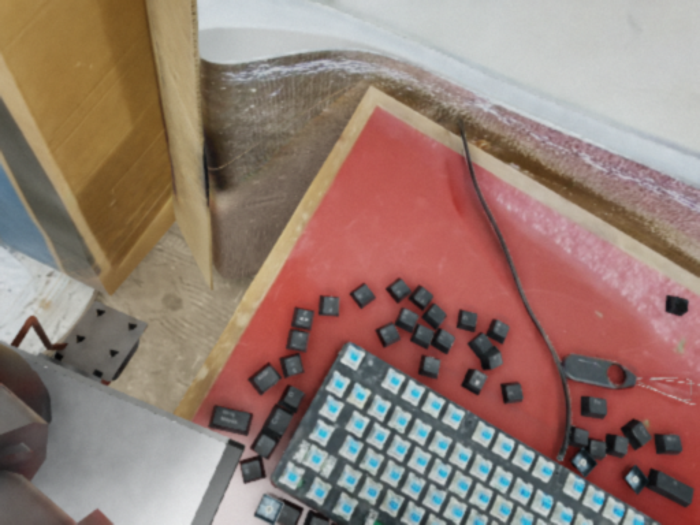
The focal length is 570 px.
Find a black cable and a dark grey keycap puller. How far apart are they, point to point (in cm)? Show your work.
Black cable: at (483, 203), depth ~ 52.9 cm
Dark grey keycap puller: at (581, 365), depth ~ 52.3 cm
Difference across the image ~ 17.4 cm
Depth difference = 52.9 - 52.3 = 0.6 cm
Total distance = sqrt(difference across the image**2 + depth difference**2) = sqrt(17.4**2 + 0.6**2) = 17.4 cm
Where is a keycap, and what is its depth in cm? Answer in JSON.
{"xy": [498, 335], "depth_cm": 51.2}
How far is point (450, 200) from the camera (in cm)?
55.3
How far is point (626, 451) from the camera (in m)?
0.503
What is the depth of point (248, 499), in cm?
44.4
